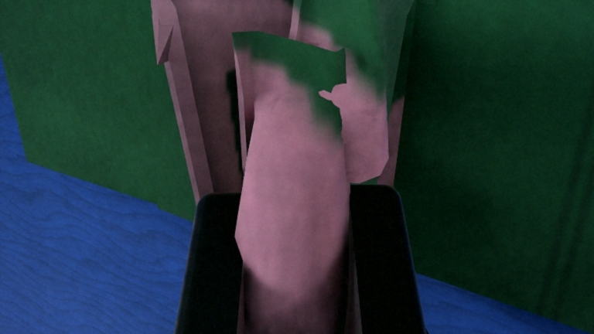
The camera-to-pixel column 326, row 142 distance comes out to 2.8 in.
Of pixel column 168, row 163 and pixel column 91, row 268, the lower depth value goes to pixel column 168, row 163.
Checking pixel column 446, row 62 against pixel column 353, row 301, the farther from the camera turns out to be pixel column 446, row 62.
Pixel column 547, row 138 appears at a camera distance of 6.0 in.
